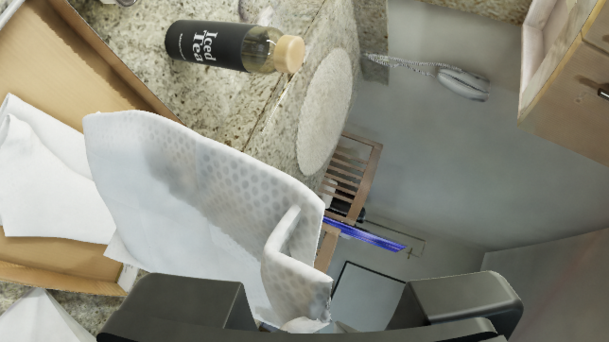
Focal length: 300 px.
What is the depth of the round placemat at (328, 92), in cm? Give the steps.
Real span ≈ 38.3 cm
Edge pixels: (307, 176), (340, 47)
Span in the image = √((340 - 307)² + (176 - 47)²) = 133 px
Distance from the camera = focal length · real span / span in the image = 300 · 38.3 / 133 = 86.4 cm
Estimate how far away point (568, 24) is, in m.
0.291
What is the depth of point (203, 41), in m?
0.380
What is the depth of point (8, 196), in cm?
21.9
